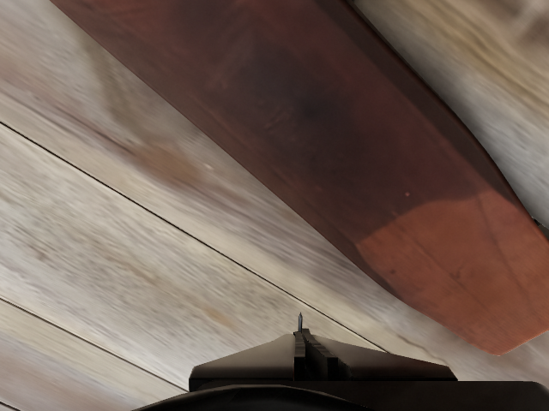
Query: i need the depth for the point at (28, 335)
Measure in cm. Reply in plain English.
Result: The range from the camera to the point at (28, 335) is 18.6 cm.
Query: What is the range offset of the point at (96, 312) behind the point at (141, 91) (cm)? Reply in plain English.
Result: The extra depth of the point at (96, 312) over the point at (141, 91) is 3.9 cm.
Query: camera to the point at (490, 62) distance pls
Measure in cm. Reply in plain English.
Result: Relative to the camera, the point at (490, 62) sits at a depth of 13.5 cm.
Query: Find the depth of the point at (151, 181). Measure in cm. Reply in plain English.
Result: The camera depth at the point at (151, 181) is 15.4 cm.
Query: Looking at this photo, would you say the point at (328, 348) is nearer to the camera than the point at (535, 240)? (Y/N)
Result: Y
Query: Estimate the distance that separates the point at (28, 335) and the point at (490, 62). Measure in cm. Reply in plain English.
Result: The estimated distance from the point at (490, 62) to the point at (28, 335) is 20.1 cm.
